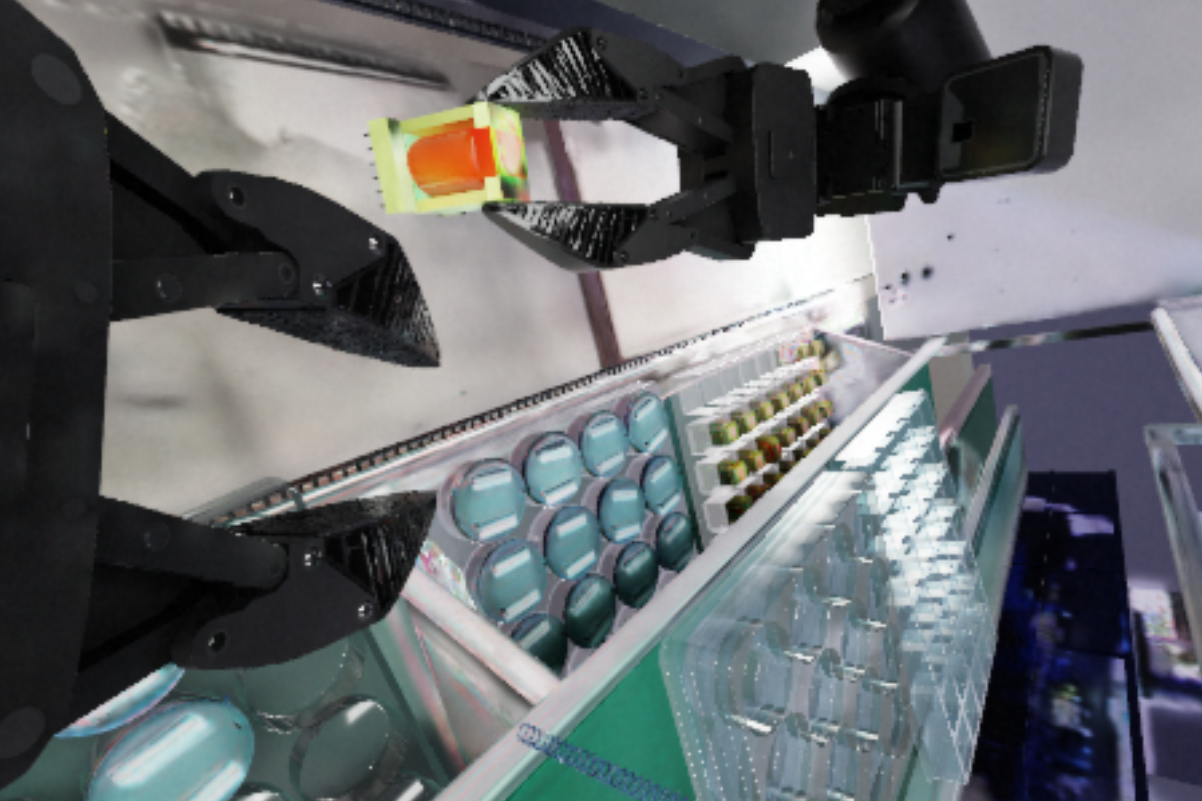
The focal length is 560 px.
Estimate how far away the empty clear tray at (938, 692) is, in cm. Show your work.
Real span ≈ 37.0 cm
Edge pixels: (874, 413), (972, 757)
Span in pixels = √((972 − 874)² + (757 − 413)²) = 358 px
Depth = focal length × real span ÷ span in pixels = 560 × 37.0 ÷ 358 = 57.9 cm
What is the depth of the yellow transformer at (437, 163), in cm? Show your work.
Real span ≈ 5.5 cm
Edge pixels: (377, 173), (524, 150)
Span in pixels = √((524 − 377)² + (173 − 150)²) = 149 px
Depth = focal length × real span ÷ span in pixels = 560 × 5.5 ÷ 149 = 20.7 cm
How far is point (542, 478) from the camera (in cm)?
44.9
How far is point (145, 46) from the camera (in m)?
0.384
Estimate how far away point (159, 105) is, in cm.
38.7
